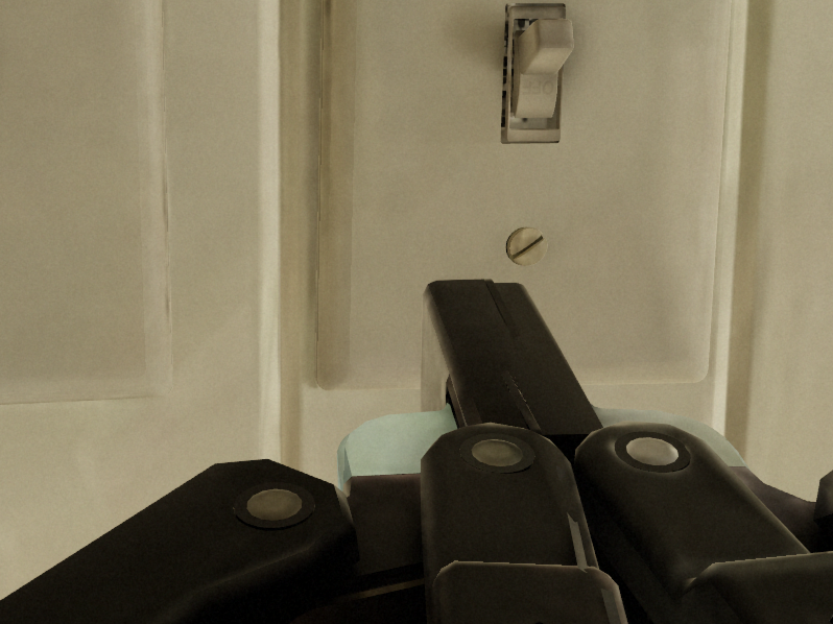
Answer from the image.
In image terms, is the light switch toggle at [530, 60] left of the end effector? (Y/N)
N
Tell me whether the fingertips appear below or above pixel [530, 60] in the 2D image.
In the 2D image, the fingertips are below pixel [530, 60].
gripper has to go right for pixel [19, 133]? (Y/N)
N
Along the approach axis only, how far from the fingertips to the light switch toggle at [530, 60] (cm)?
10 cm or so.
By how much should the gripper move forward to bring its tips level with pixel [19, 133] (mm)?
Approximately 102 mm.
